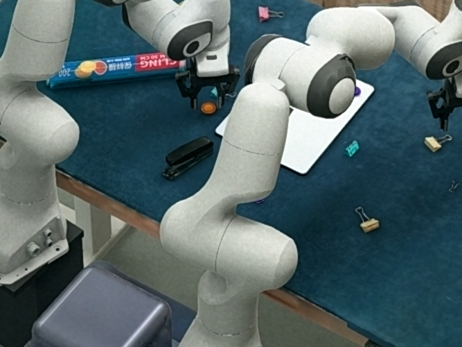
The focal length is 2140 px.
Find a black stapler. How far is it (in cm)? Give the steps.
Pixel: (182, 163)
Edge pixels: (162, 172), (211, 140)
Size in pixels = √((211 − 162)² + (172 − 140)²) = 59 px
Actual size ≈ 12.0 cm
Distance from the camera = focal length × actual size ÷ size in pixels = 2140 × 12.0 ÷ 59 = 435.3 cm
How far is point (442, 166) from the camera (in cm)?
441.6
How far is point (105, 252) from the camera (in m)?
5.182
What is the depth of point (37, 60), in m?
3.897
